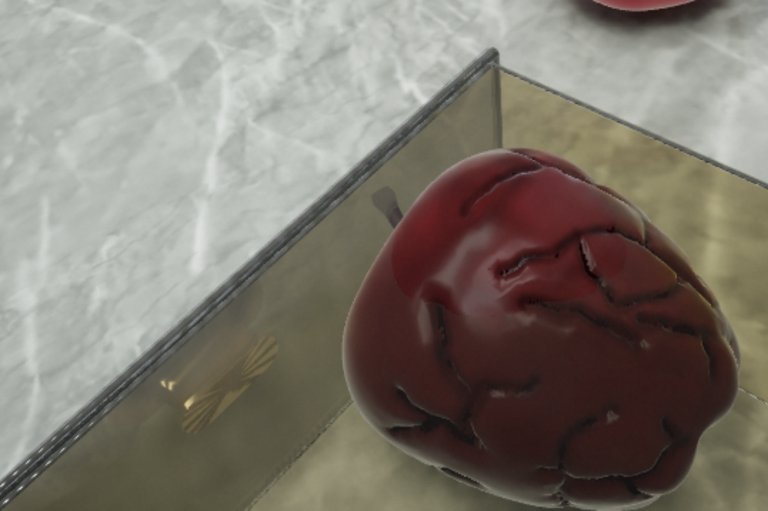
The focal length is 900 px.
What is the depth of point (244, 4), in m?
0.310
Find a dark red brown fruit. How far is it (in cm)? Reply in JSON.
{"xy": [508, 249], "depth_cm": 14.6}
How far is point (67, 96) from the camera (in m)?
0.291
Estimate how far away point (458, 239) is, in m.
0.148
